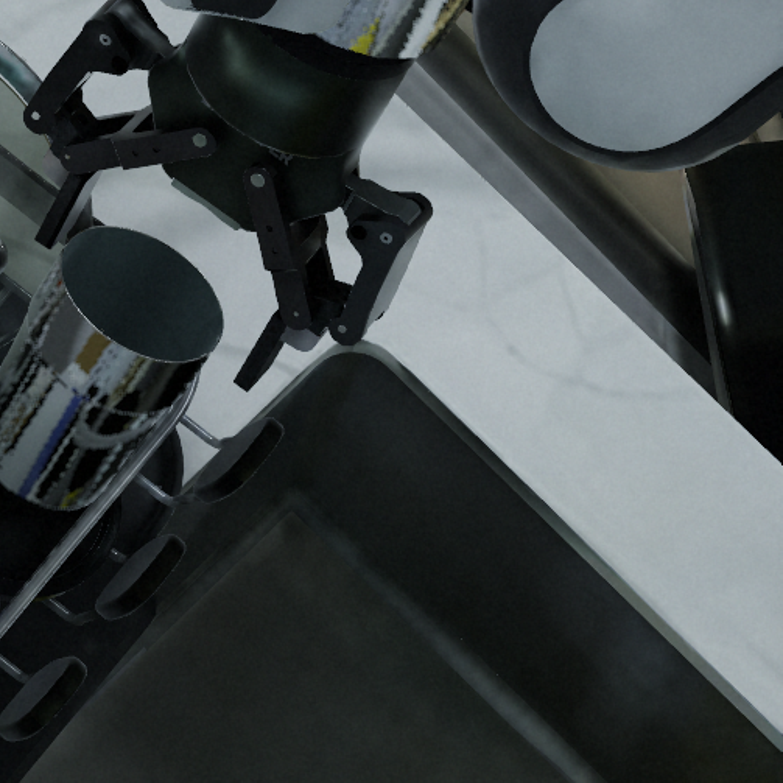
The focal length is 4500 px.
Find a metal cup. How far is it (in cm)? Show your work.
Pixel: (72, 405)
Opposite edges: (1, 488), (175, 249)
Apparent size = sqrt((175 - 1)^2 + (488 - 249)^2) = 296 px
True size ≈ 11.2 cm
Distance from the camera = focal length * true size / apparent size = 4500 * 11.2 / 296 = 170.3 cm
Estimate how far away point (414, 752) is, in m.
2.037
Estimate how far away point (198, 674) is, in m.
2.039
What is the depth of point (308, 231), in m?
1.640
